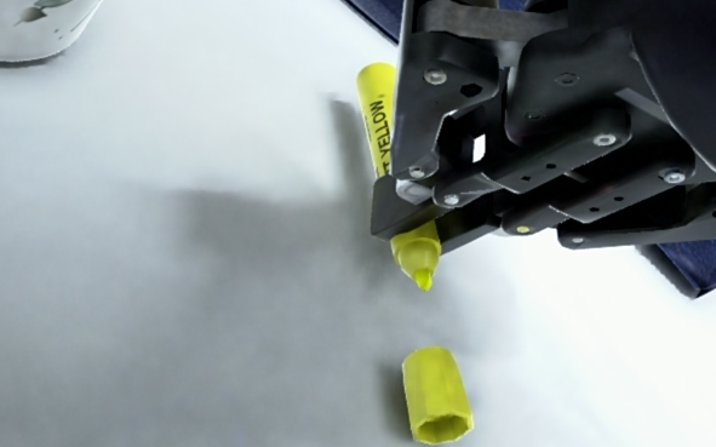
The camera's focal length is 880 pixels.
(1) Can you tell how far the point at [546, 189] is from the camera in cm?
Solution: The depth is 25.7 centimetres.
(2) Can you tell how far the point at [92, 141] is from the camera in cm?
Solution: The depth is 26.4 centimetres.
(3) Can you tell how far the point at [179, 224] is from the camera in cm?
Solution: The depth is 26.2 centimetres.
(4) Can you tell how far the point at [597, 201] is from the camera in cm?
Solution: The depth is 24.2 centimetres.
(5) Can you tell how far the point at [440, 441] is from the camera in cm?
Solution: The depth is 26.0 centimetres.
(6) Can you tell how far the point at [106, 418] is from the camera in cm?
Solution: The depth is 20.7 centimetres.
